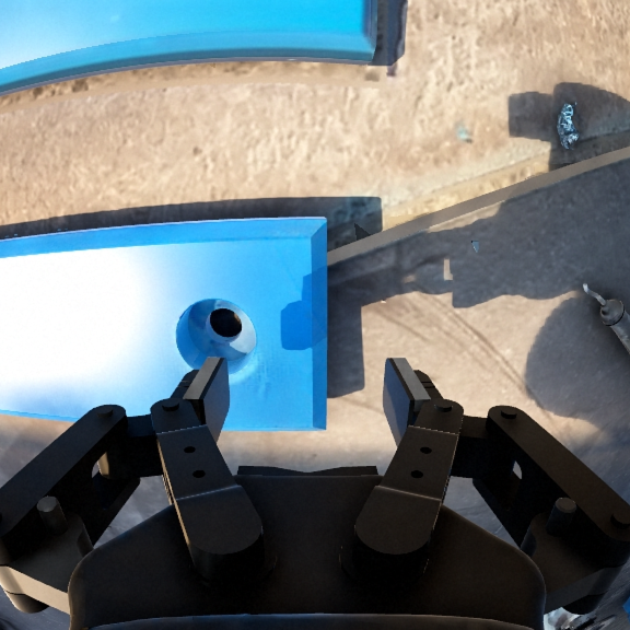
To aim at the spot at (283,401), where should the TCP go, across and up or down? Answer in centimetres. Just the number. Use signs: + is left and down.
[1.1, 2.8]
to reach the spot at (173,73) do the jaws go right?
No.
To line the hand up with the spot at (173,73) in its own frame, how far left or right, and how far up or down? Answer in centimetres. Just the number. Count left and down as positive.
[7.3, -14.1]
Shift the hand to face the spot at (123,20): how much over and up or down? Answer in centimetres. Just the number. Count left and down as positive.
[8.7, -16.1]
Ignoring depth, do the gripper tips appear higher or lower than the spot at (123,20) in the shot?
Lower.
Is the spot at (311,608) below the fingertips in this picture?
Yes.
